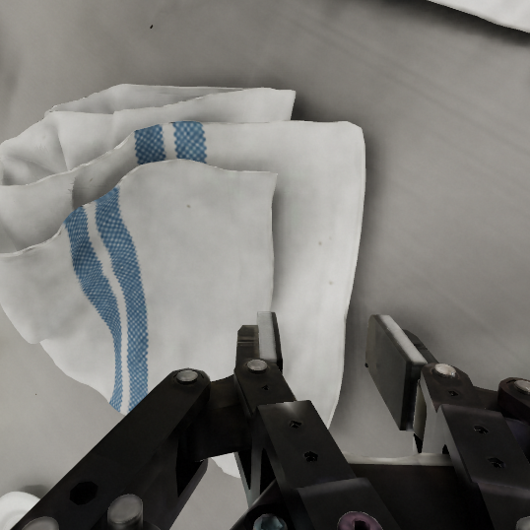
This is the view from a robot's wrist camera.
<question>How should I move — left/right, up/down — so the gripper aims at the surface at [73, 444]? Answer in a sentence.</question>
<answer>That's 0.15 m left and 0.14 m down.</answer>
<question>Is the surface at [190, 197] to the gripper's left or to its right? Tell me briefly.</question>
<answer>Confirmed: left.</answer>
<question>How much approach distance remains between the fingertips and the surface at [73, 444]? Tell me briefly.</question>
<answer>Approximately 0.13 m.</answer>
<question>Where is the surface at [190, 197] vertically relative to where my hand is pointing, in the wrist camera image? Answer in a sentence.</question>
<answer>Go 0.05 m up.</answer>
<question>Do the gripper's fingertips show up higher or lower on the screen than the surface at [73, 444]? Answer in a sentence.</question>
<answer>The gripper's fingertips are higher in the frame.</answer>
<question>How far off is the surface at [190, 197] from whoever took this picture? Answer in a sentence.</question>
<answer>The camera is 0.17 m from the surface at [190, 197].</answer>
